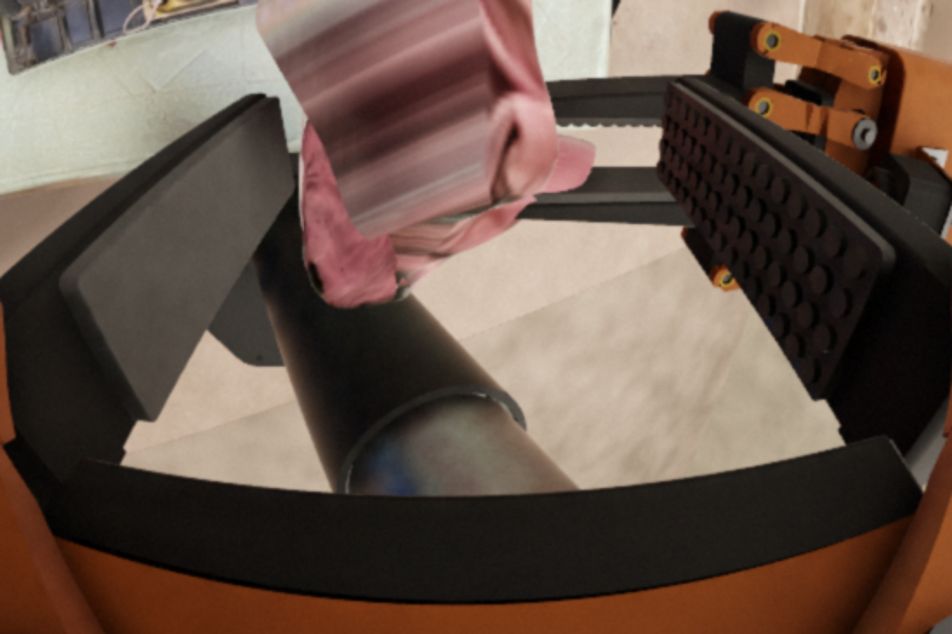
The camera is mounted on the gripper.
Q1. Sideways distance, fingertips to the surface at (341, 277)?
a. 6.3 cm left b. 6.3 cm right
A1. a.

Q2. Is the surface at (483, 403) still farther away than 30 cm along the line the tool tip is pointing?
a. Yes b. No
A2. b.

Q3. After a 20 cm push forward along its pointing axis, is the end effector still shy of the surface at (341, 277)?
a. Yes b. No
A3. b.

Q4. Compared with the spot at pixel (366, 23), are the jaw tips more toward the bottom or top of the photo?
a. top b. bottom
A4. b.

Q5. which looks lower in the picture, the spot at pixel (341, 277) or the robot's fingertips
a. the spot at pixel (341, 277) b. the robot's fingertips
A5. a.

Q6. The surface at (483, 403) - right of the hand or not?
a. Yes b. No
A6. a.

